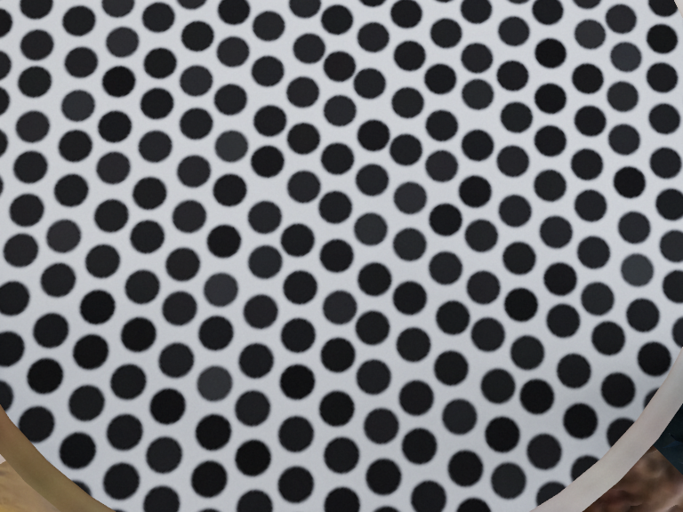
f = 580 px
line length the spot at (515,195) to the spot at (150,209) (mm)	42
the spot at (150,209) depth from viewpoint (mm)	67
camera range to the spot at (88,396) (mm)	64
